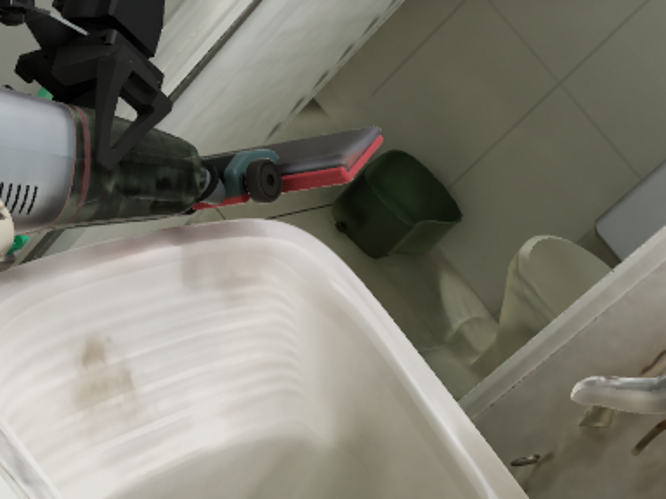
### Given the handheld vacuum cleaner at (177, 177) and point (314, 409), return the one closer to the camera. Reply in plain English.
Of the handheld vacuum cleaner at (177, 177) and point (314, 409), the lower depth value goes to the handheld vacuum cleaner at (177, 177).

### depth of point (207, 414)
No need to be exact. Reply in plain English.
In this image, the depth of point (207, 414) is roughly 1.3 meters.

### What's the depth of point (295, 149) in this frame? No need to be exact. Reply in plain English.
Point (295, 149) lies at roughly 1.3 meters from the camera.

### How far is point (222, 201) from where the picture was taken? No need to be exact. Reply in plain English.
The image puts point (222, 201) at a depth of 1.2 meters.

